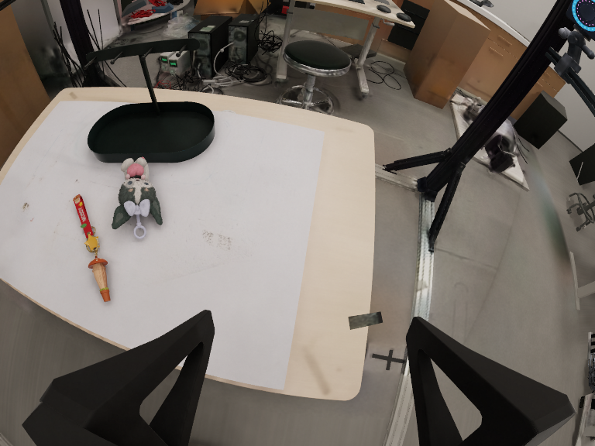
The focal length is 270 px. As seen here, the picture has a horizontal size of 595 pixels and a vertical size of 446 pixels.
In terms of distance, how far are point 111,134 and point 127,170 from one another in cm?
19.3

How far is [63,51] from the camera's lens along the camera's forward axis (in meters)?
0.808

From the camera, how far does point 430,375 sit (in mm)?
87

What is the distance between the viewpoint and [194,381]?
0.291 feet

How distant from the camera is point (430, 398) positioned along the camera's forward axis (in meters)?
0.080

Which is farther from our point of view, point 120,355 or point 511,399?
point 120,355

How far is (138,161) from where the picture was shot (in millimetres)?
400

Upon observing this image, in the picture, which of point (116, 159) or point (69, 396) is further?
point (116, 159)

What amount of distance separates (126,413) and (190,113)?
1.956 feet

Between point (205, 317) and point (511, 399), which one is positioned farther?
point (205, 317)

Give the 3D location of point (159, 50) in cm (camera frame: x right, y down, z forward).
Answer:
(-23.9, -30.0, 35.4)

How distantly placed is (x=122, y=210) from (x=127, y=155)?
0.435ft

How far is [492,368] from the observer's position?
5.6cm

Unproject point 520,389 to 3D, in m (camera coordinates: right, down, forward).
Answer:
(0.058, 0.043, 0.042)

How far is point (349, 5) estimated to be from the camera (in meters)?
1.048

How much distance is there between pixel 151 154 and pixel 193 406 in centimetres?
46.4

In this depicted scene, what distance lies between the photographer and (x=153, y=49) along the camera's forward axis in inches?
13.67

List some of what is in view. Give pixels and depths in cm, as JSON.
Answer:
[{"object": "black hook stand", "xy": [146, 125], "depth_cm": 49.8}, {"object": "red strap keychain", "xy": [100, 273], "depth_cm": 33.1}]
